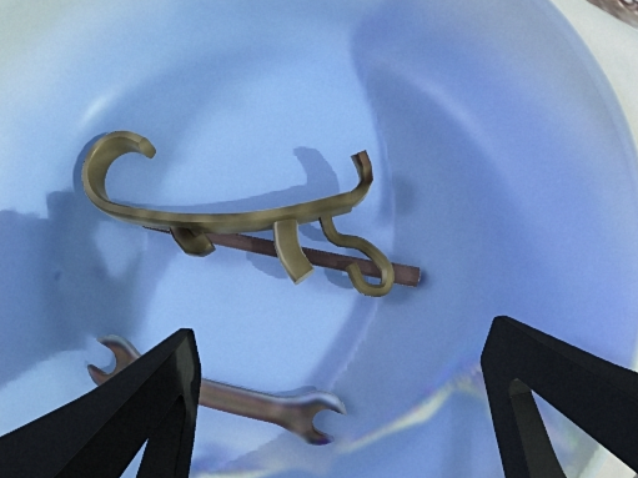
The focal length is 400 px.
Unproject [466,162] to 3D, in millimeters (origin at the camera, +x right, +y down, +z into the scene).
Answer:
(75, -38, 193)

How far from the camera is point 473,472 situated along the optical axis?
13.7 cm

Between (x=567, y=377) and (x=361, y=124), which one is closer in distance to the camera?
(x=567, y=377)

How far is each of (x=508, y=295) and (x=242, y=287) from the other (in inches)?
4.95

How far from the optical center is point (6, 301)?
15.6 centimetres

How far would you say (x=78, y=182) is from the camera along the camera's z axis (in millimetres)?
194

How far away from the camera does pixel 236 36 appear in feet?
0.648

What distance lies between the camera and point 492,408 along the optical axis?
0.080 meters

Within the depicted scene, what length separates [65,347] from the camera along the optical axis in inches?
7.00

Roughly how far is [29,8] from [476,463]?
279mm

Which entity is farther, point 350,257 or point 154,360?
point 350,257

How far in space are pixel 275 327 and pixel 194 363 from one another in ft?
0.345

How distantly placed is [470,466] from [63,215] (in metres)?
0.234

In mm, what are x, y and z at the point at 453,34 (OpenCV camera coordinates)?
(63, -93, 161)

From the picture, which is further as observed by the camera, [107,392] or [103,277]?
[103,277]

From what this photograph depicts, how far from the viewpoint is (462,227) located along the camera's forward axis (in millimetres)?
195

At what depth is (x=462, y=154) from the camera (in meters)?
0.193
